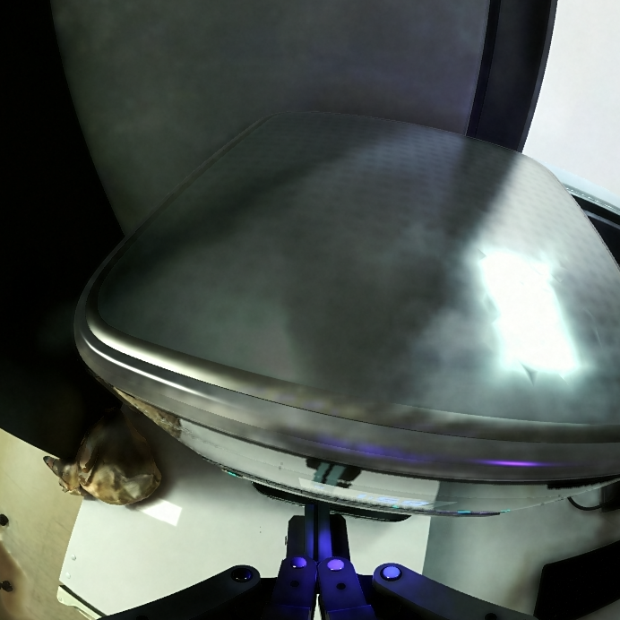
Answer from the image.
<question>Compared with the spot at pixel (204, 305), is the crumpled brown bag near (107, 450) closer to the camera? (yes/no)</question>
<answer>no</answer>
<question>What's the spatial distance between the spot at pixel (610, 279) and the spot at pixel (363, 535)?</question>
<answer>From the spot at pixel (610, 279) to the spot at pixel (363, 535) it is 37.6 cm.</answer>
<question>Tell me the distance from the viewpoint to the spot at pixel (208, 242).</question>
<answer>The spot at pixel (208, 242) lies at roughly 8.4 cm from the camera.</answer>
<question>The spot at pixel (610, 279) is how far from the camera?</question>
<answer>The range from the camera to the spot at pixel (610, 279) is 7.7 cm.</answer>
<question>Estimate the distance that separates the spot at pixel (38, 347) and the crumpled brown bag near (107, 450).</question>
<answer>The vector from the spot at pixel (38, 347) to the crumpled brown bag near (107, 450) has a length of 15.7 cm.</answer>
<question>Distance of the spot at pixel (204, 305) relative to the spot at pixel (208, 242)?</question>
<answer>In the real scene, the spot at pixel (208, 242) and the spot at pixel (204, 305) are separated by 2.4 cm, point to point.</answer>
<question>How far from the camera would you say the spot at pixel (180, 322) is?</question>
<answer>From where the picture was taken, the spot at pixel (180, 322) is about 6.6 cm away.</answer>
